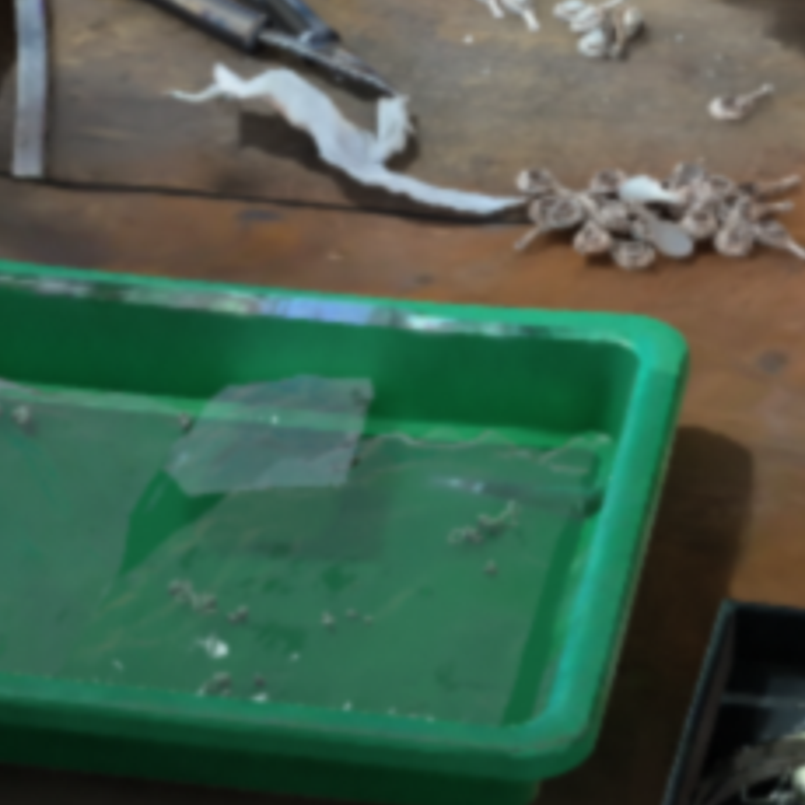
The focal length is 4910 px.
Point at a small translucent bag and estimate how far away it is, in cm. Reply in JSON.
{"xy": [225, 442], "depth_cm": 125.4}
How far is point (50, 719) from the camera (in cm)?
114.3
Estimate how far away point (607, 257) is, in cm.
136.8
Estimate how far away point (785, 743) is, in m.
1.160
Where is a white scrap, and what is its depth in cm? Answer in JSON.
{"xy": [285, 89], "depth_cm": 139.4}
